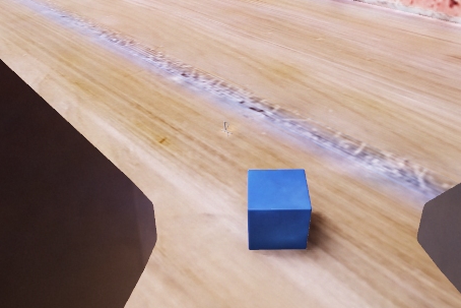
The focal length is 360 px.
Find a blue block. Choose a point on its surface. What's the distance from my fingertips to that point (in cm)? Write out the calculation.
Where the fingertips would meet: pixel (287, 219), depth ≈ 9.9 cm
Blue block: pixel (270, 229), depth ≈ 14.6 cm
Forward = object depth − fingertip depth = 14.6 − 9.9 = 4.7 cm
Right of the fingertips ≈ -0.2 cm
Down from the fingertips ≈ 0.8 cm
Total distance = √(forward² + right² + down²) = √(4.7² + (-0.2)² + 0.8²) = 4.8 cm
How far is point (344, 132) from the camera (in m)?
0.224
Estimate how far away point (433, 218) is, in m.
0.092
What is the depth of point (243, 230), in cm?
16.5
